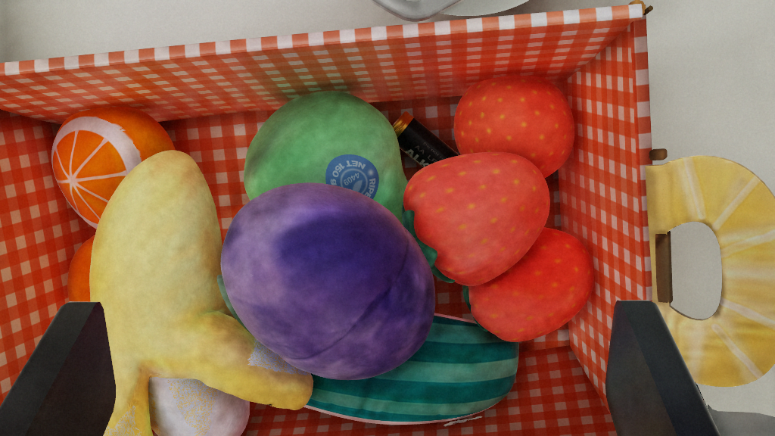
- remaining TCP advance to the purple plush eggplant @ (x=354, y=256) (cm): 12.0
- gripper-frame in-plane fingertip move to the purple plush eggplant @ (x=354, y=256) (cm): left 0.6, then down 5.3
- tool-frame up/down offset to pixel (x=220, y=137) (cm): down 5.7
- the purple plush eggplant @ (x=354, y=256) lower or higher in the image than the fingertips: higher
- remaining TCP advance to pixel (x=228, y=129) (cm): 24.2
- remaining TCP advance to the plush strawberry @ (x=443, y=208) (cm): 15.1
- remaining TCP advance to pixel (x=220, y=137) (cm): 24.2
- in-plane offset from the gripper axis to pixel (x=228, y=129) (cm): left 6.7, then down 5.4
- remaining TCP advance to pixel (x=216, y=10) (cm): 26.2
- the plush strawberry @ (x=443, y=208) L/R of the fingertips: right
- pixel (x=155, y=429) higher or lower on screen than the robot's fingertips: lower
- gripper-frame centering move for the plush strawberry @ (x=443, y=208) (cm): right 2.5, then down 5.0
